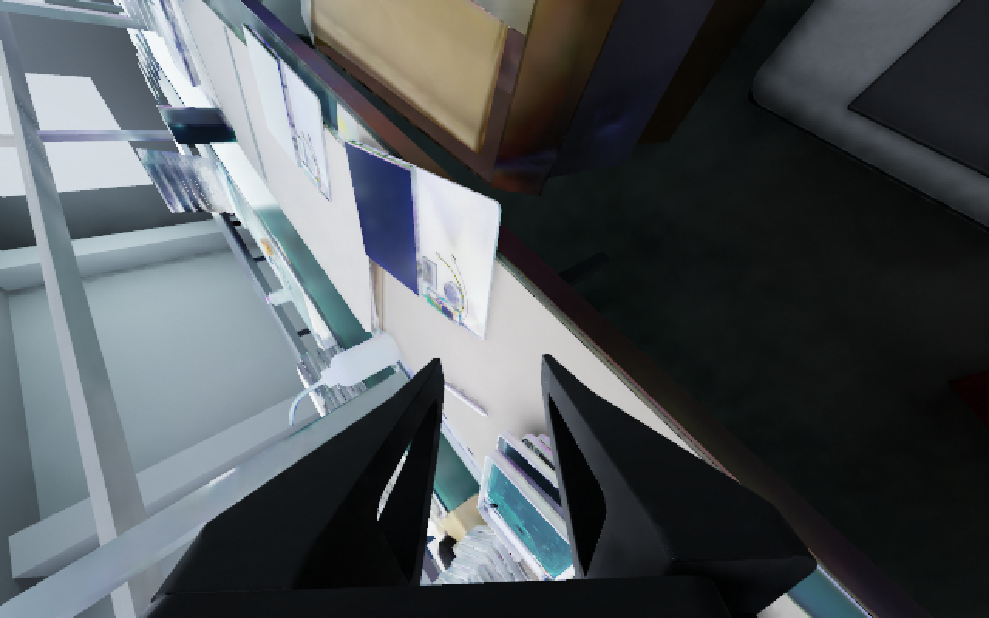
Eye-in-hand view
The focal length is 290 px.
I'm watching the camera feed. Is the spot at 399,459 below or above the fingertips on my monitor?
below
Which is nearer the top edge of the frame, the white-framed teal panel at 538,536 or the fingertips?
the fingertips
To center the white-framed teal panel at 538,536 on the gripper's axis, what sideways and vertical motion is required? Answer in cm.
4.3 to the right, then 24.5 down
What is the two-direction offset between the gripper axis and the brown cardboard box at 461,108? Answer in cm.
3.1 to the left, then 10.4 up
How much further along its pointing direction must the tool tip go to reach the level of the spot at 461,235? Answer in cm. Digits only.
18.3
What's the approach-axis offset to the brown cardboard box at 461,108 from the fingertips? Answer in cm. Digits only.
30.8
